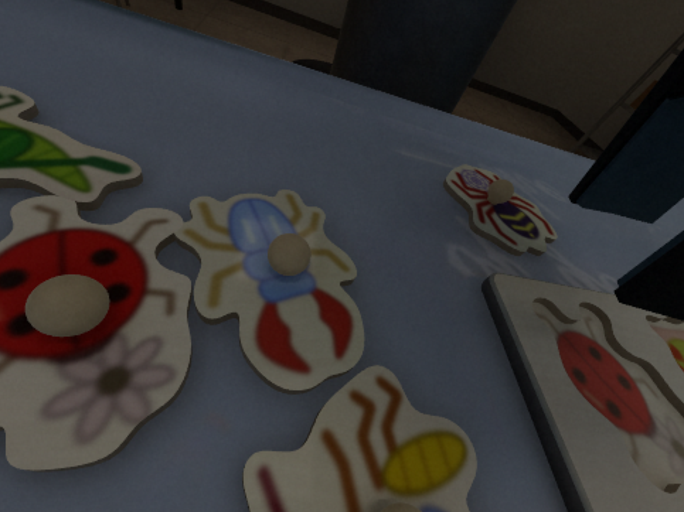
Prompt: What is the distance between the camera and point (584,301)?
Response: It's about 4.6 in away.

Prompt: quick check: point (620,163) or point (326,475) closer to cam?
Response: It looks like point (326,475) is nearer.

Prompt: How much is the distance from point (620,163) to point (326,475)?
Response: Just about 5.1 in.

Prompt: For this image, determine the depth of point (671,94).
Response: It's about 3.3 in away.

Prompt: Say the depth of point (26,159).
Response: About 3.4 in from the camera.

